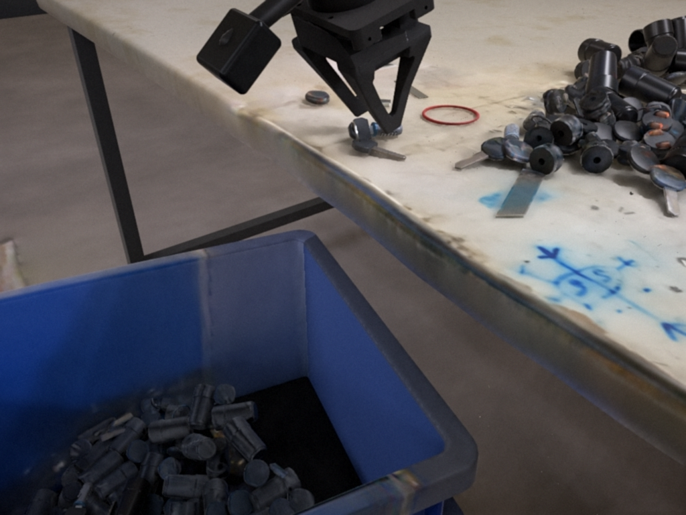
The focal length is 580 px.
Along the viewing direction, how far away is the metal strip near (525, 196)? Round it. 37 centimeters.
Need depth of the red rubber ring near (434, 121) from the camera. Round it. 49 centimeters.
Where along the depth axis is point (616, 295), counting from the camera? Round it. 29 centimeters.
